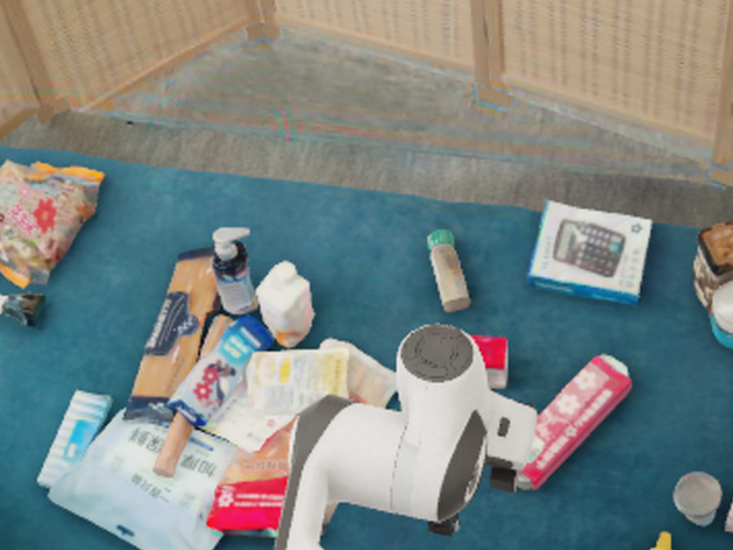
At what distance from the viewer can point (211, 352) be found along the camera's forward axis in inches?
94.15

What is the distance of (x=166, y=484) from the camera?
2.322 metres

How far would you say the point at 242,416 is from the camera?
2362 millimetres

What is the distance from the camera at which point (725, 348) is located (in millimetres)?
2368

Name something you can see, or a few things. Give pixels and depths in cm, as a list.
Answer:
- pale blue bag (126,505): 231.0 cm
- long pink-red packet (595,391): 231.7 cm

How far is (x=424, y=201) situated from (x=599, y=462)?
0.464 m

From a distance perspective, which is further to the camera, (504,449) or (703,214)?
(703,214)

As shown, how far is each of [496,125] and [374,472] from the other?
189.7cm

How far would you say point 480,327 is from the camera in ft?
7.928

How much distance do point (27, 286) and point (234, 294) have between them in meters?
0.319

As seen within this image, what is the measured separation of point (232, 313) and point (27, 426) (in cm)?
32.1

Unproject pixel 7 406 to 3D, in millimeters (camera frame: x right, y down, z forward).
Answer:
(-495, 181, 2422)

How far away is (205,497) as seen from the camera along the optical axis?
7.581ft

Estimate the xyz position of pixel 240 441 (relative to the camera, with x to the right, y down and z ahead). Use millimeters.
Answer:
(-167, 220, 2343)

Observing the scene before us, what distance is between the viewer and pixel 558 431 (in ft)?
7.528

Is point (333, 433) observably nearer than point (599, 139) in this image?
Yes

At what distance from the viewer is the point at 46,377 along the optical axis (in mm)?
2439

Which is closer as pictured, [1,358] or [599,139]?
[1,358]
